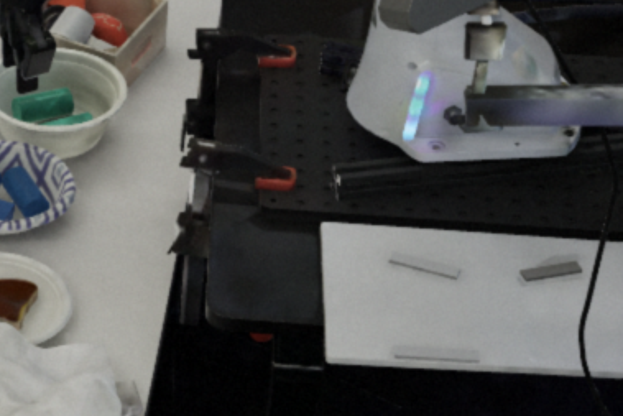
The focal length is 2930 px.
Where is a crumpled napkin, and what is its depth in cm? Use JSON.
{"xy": [40, 403], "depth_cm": 268.5}
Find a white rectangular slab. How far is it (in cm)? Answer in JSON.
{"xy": [510, 324], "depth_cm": 261.5}
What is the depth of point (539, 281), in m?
2.669
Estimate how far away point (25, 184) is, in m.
2.963
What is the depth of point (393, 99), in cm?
275.6
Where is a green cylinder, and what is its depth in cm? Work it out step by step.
Location: (48, 102)
Edge pixels: (13, 112), (72, 99)
Apparent size = √((72 - 13)² + (112 - 99)²) = 60 px
Physical size ≈ 6.4 cm
Distance from the camera = focal length × physical size / apparent size = 2930 × 6.4 / 60 = 312.5 cm
